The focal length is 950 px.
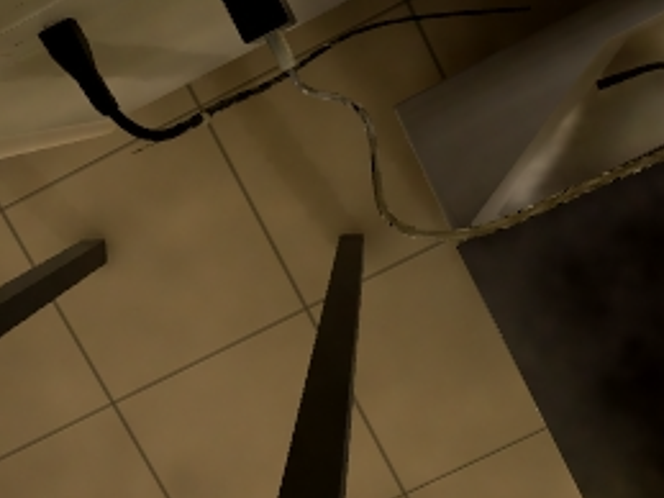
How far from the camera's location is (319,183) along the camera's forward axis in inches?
65.71

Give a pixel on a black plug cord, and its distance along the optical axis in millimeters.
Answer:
[70,55], 433 millimeters

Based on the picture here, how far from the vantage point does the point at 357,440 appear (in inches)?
69.02

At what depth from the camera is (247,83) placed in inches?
64.70

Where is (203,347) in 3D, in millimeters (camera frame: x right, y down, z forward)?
(-230, 181, 1734)

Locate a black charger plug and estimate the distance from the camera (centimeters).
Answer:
(255, 3), 41.0 centimeters

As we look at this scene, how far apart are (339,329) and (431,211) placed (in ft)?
2.144

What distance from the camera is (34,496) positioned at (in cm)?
180.3

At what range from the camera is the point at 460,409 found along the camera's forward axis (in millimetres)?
1733

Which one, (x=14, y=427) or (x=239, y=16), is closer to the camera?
(x=239, y=16)

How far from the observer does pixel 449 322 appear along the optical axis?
1.704 m

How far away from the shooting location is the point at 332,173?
1.665 metres

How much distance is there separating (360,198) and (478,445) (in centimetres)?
50.8

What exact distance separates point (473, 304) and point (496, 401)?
19.0cm

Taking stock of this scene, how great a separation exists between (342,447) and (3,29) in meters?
0.426

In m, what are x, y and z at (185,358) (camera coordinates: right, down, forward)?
(-0.263, 0.200, 1.739)

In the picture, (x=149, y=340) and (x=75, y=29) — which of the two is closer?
(x=75, y=29)

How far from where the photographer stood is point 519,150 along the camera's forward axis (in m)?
0.446
